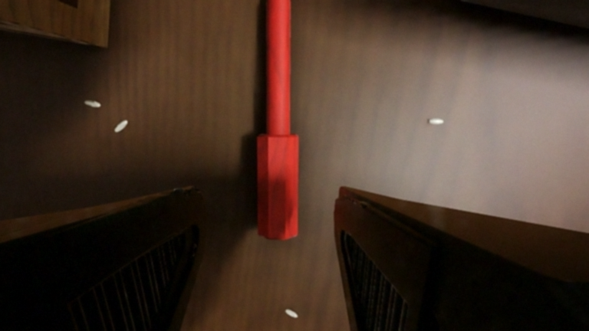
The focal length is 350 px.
Question: In this picture, how far from the camera is the spot at pixel (141, 139) in inches? Reply in plain English.
Answer: 5.1 inches, roughly.

Question: Looking at this photo, what's the depth of the peg at (271, 175) in inches? Reply in plain English.
Answer: It's 4.6 inches away.

Question: i need the depth for the spot at pixel (391, 80)
(Unit: inches) Reply in plain English.
Answer: Maybe 4.9 inches.

Question: Along the viewing direction, how far away is the spot at pixel (455, 166) in inches? Reply in plain English.
Answer: About 5.1 inches.

Question: Based on this photo, what's the distance between the spot at pixel (141, 139) and the peg at (271, 175) in inches? Reply in plain English.
Answer: About 2.1 inches.

